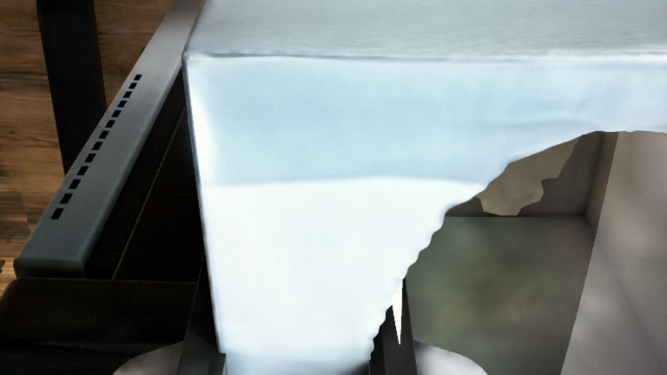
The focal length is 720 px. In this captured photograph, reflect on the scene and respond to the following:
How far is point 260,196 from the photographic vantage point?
96 millimetres

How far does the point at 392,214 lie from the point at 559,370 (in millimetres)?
125

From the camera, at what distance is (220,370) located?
0.110m

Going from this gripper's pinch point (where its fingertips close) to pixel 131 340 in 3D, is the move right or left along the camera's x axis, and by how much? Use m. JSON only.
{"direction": "left", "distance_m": 0.072}

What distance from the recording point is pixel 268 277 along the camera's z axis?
0.341 feet

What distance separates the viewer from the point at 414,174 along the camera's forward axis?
94 millimetres

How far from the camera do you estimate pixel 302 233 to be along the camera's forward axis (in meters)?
0.100

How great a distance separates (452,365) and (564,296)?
0.121m

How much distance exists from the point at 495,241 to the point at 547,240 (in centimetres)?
1.8

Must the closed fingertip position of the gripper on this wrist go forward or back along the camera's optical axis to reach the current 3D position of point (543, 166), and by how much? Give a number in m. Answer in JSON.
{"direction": "forward", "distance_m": 0.058}

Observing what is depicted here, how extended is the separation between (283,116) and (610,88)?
0.040m

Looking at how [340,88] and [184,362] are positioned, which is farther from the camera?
[184,362]

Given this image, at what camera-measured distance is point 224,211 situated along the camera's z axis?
98 mm

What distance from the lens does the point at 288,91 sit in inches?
3.47

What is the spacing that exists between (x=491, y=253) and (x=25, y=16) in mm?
1089

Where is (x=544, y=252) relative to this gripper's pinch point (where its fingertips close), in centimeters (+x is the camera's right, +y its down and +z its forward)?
(7.6, 0.3, 9.8)

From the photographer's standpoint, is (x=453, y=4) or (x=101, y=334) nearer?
(x=453, y=4)

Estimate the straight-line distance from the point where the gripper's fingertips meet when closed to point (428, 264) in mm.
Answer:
100

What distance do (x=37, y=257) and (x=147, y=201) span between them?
59 millimetres

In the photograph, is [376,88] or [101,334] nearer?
[376,88]

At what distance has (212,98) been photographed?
0.291 ft

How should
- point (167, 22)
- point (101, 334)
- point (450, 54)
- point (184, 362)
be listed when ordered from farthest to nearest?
point (167, 22) > point (101, 334) > point (184, 362) > point (450, 54)

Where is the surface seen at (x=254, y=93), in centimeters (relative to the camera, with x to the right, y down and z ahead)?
(-1.0, -1.2, 8.8)

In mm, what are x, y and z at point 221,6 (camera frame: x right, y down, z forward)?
(-15, -25, 99)

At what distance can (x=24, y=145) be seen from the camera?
4.163 ft

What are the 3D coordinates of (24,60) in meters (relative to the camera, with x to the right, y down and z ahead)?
(-0.506, -0.209, 1.182)

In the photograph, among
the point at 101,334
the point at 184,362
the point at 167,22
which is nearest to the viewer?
the point at 184,362
